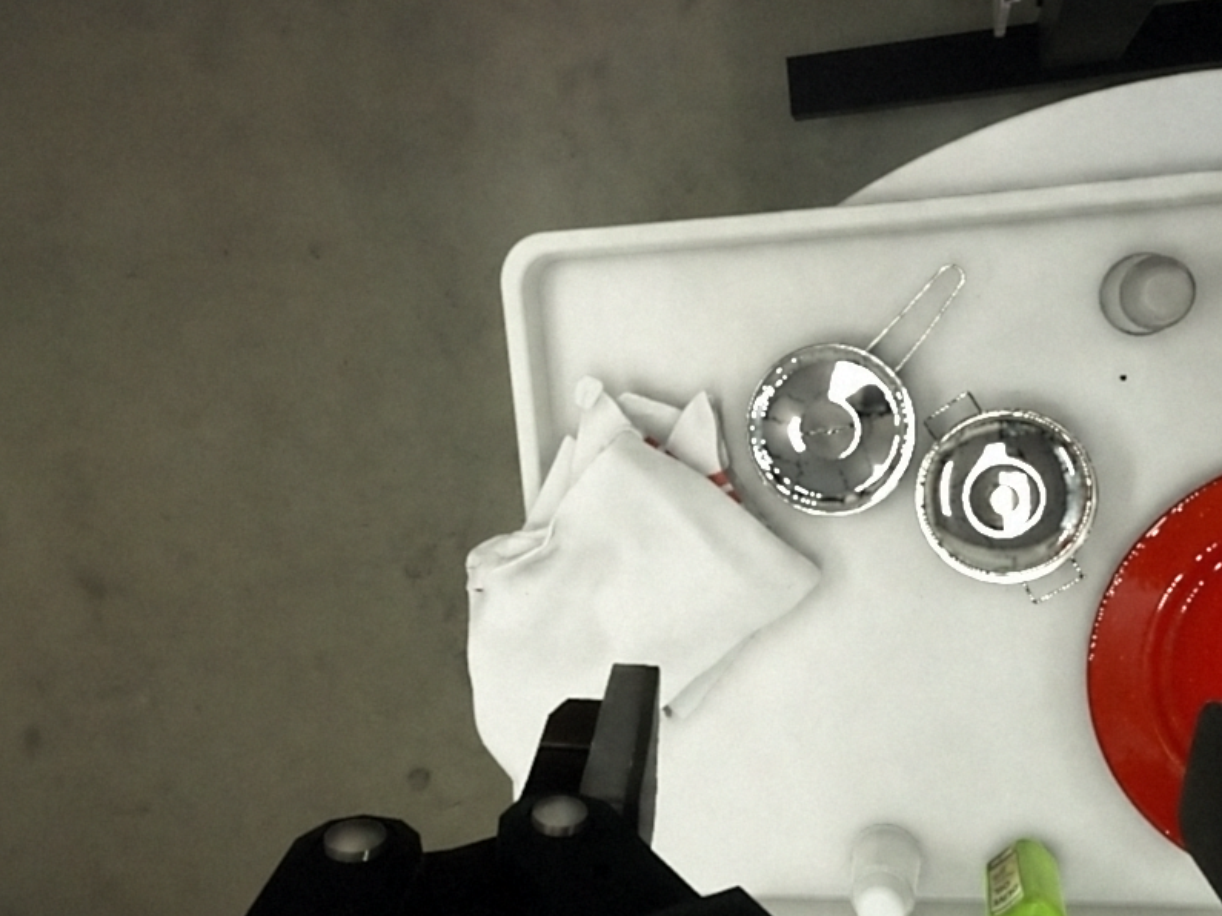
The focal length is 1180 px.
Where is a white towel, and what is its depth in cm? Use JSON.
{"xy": [675, 587], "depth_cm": 68.1}
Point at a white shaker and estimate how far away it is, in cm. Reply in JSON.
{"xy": [881, 850], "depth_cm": 72.1}
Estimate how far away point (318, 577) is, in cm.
163.0
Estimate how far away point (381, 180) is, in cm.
151.4
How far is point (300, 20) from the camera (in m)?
1.499
